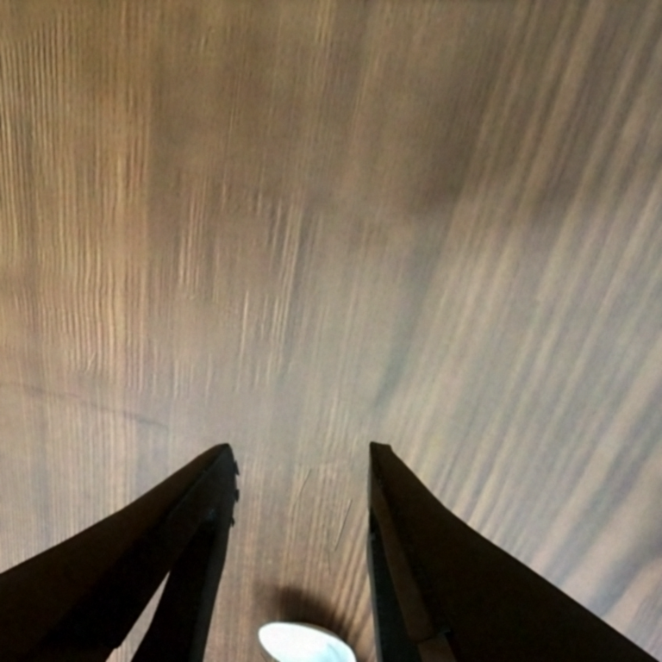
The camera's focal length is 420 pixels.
Operator: In this picture, how far from the camera is the point at 424,352?
Robot: About 183 mm
Operator: So how far is the point at 434,187 from the point at 391,58?
Robot: About 47 mm
Operator: distance from camera to the point at 391,58?
Robot: About 150 mm
Operator: Where along the depth axis is the point at 411,39, counting from the camera?
Robot: About 148 mm
Operator: What's the distance from my viewpoint to the point at 434,187?
Robot: About 162 mm
Operator: Guess how far the point at 661,531 is from the lens.
Robot: About 198 mm
